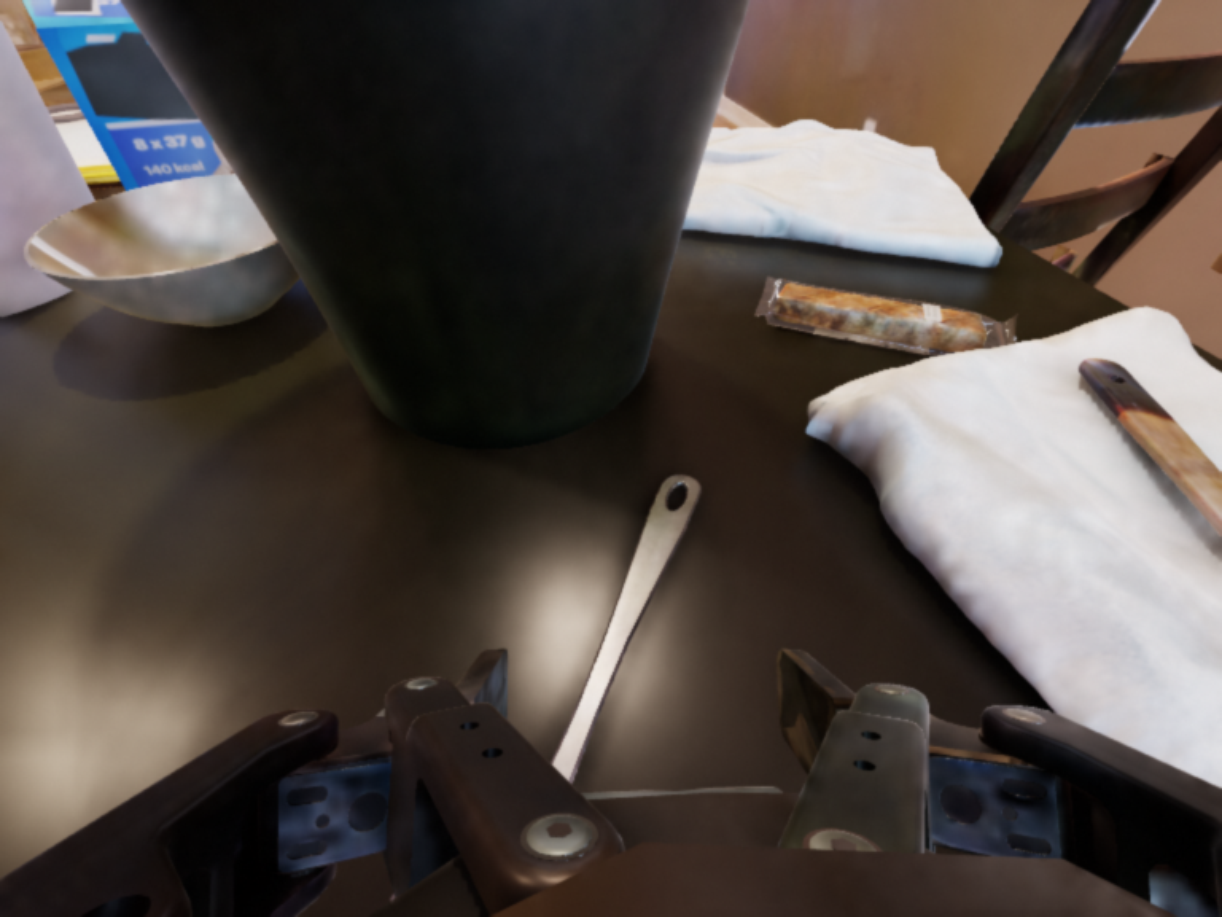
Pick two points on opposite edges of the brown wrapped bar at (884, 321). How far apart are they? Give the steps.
True size ≈ 15.6 cm
Endpoints: (759, 302), (1016, 341)
Apparent size = √((1016 − 759)² + (341 − 302)²) = 260 px
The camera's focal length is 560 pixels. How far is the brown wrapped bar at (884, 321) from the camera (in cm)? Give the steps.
Depth = focal length × true size ÷ apparent size = 560 × 15.6 ÷ 260 = 33.6 cm
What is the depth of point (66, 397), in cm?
32.2
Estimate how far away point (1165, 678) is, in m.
0.174
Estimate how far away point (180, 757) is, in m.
0.185
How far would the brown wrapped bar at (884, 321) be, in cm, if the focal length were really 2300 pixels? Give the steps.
Depth = focal length × true size ÷ apparent size = 2300 × 15.6 ÷ 260 = 138.0 cm
